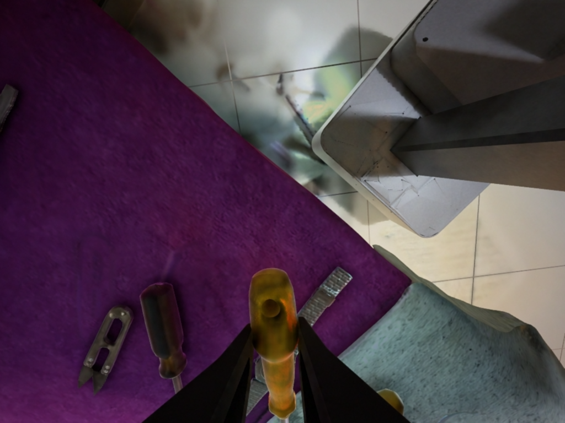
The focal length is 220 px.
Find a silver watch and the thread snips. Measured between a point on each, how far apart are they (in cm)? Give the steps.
Silver watch: at (310, 308), depth: about 17.2 cm
Thread snips: at (86, 374), depth: about 18.6 cm
Offset across the image: about 19.9 cm
Depth offset = 18.6 - 17.2 = 1.4 cm
Total distance = sqrt(offset across the image^2 + depth offset^2) = sqrt(19.9^2 + 1.4^2) = 19.9 cm
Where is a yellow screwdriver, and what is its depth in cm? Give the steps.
Pixel: (275, 331)
Opposite edges: (254, 347), (297, 343)
Apparent size = sqrt((297 - 254)^2 + (347 - 343)^2) = 43 px
Physical size: about 2.0 cm
Depth = focal length * physical size / apparent size = 220 * 2.0 / 43 = 10.2 cm
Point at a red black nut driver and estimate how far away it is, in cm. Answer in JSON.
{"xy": [169, 321], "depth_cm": 15.7}
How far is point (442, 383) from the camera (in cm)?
19.4
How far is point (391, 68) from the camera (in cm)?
59.2
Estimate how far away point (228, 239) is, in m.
0.164
